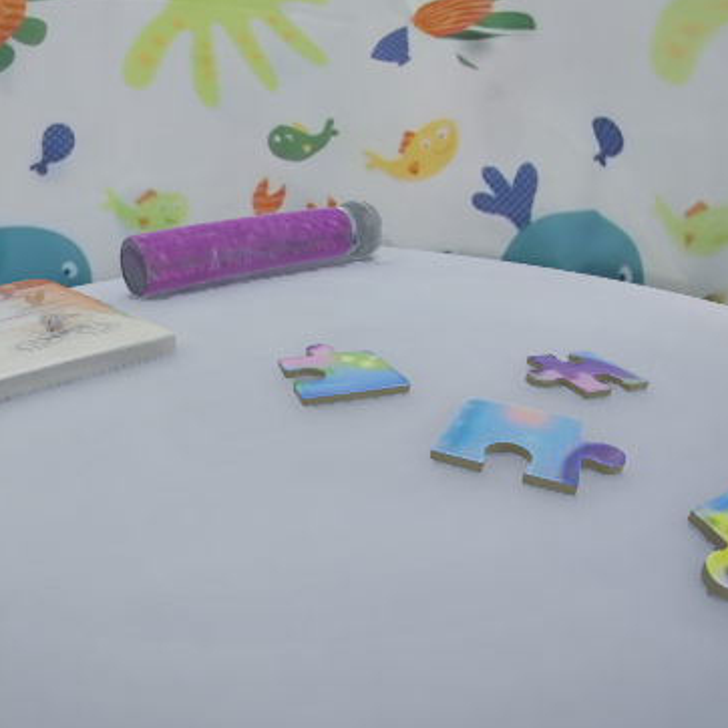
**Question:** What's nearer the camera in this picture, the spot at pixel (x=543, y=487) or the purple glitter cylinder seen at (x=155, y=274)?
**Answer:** the spot at pixel (x=543, y=487)

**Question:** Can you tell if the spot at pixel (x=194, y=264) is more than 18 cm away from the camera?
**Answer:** yes

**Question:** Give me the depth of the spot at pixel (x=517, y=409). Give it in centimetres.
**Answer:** approximately 10.4 cm

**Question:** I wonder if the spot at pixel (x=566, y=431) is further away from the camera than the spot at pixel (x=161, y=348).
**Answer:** no

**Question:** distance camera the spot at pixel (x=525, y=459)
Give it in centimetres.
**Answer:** approximately 8.7 cm

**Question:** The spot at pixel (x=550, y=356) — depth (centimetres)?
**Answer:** approximately 14.1 cm

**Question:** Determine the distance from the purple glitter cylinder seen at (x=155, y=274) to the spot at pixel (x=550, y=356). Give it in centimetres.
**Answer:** approximately 20.1 cm

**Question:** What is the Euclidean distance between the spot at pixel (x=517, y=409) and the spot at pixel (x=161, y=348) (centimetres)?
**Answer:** approximately 11.1 cm

